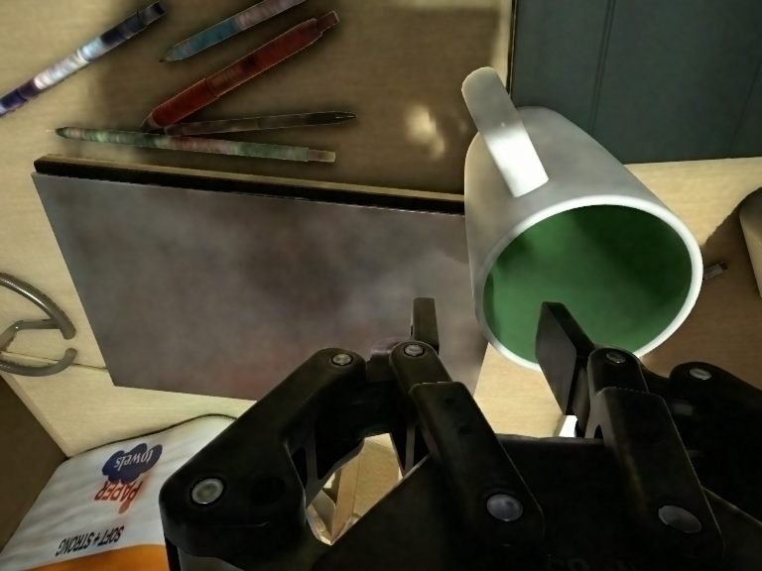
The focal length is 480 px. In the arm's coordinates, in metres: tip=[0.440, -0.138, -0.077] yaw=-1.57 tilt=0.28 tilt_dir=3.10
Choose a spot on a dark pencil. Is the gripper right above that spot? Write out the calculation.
Dark pencil: at (321, 118)
Where the gripper would land: (479, 283)
Gap right in the picture ~ -0.089 m
Gap up in the picture ~ 0.008 m
Picture right, in the arm's axes = (cos(yaw), sin(yaw)) = (cos(-1.57), sin(-1.57)) = (0.001, -1.000)
Picture up, in the arm's axes = (-sin(yaw), cos(yaw)) = (1.000, 0.001)
Move = gap right * picture right + gap up * picture up = -0.089 * (0.001, -1.000) + 0.008 * (1.000, 0.001) = (0.008, 0.089) m
Target = tip + move = (0.440, -0.138) + (0.008, 0.089) = (0.448, -0.049) m
Length of the move = sqrt(0.008**2 + 0.089**2) = 0.089 m
Lined up (within 0.02 m)? 0.089 >= 0.02, so no
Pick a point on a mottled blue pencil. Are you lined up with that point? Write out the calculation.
Mottled blue pencil: at (194, 47)
Where the gripper would land: (479, 283)
Gap right in the picture ~ -0.164 m
Gap up in the picture ~ 0.048 m
Picture right, in the arm's axes = (cos(yaw), sin(yaw)) = (cos(-1.57), sin(-1.57)) = (0.001, -1.000)
Picture up, in the arm's axes = (-sin(yaw), cos(yaw)) = (1.000, 0.001)
Move = gap right * picture right + gap up * picture up = -0.164 * (0.001, -1.000) + 0.048 * (1.000, 0.001) = (0.048, 0.164) m
Target = tip + move = (0.440, -0.138) + (0.048, 0.164) = (0.488, 0.026) m
Length of the move = sqrt(0.048**2 + 0.164**2) = 0.171 m
Lined up (within 0.02 m)? 0.171 >= 0.02, so no
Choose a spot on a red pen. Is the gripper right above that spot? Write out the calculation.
Red pen: at (287, 41)
Where the gripper would land: (479, 283)
Gap right in the picture ~ -0.106 m
Gap up in the picture ~ 0.054 m
Picture right, in the arm's axes = (cos(yaw), sin(yaw)) = (cos(-1.57), sin(-1.57)) = (0.001, -1.000)
Picture up, in the arm's axes = (-sin(yaw), cos(yaw)) = (1.000, 0.001)
Move = gap right * picture right + gap up * picture up = -0.106 * (0.001, -1.000) + 0.054 * (1.000, 0.001) = (0.054, 0.106) m
Target = tip + move = (0.440, -0.138) + (0.054, 0.106) = (0.494, -0.032) m
Length of the move = sqrt(0.054**2 + 0.106**2) = 0.119 m
Lined up (within 0.02 m)? 0.119 >= 0.02, so no
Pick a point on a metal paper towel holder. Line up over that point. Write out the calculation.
Metal paper towel holder: at (63, 322)
Where the gripper would land: (479, 283)
Gap right in the picture ~ -0.343 m
Gap up in the picture ~ -0.190 m
Picture right, in the arm's axes = (cos(yaw), sin(yaw)) = (cos(-1.57), sin(-1.57)) = (0.001, -1.000)
Picture up, in the arm's axes = (-sin(yaw), cos(yaw)) = (1.000, 0.001)
Move = gap right * picture right + gap up * picture up = -0.343 * (0.001, -1.000) + (-0.190) * (1.000, 0.001) = (-0.190, 0.343) m
Target = tip + move = (0.440, -0.138) + (-0.190, 0.343) = (0.250, 0.205) m
Length of the move = sqrt((-0.190)**2 + 0.343**2) = 0.392 m
Lined up to begin with (within 0.02 m)? 0.392 >= 0.02, so no
